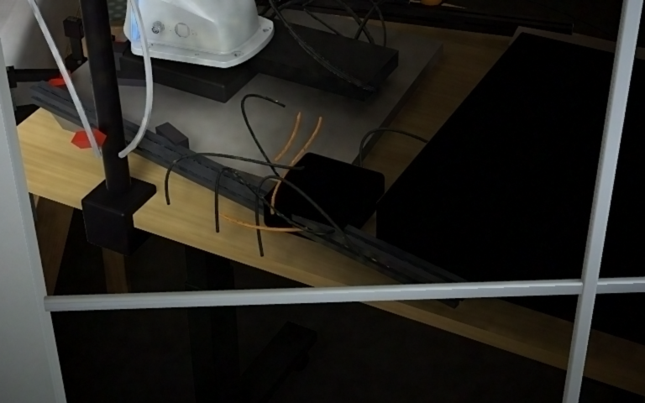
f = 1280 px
The camera is separated from pixel column 54, row 22 by 2.38 meters.
The distance from the camera to pixel column 223, row 36 is 1.80 meters.
Depth-wise, of pixel column 216, row 228 and pixel column 172, row 92, the nearer is pixel column 216, row 228.
The distance between the lens and pixel column 454, row 194 is 1.51 meters.
Between pixel column 507, row 84 and pixel column 284, row 353, the one that lies farther from the camera is pixel column 284, row 353.
The estimated distance from pixel column 172, row 92 to pixel column 216, row 228 is 0.36 meters.
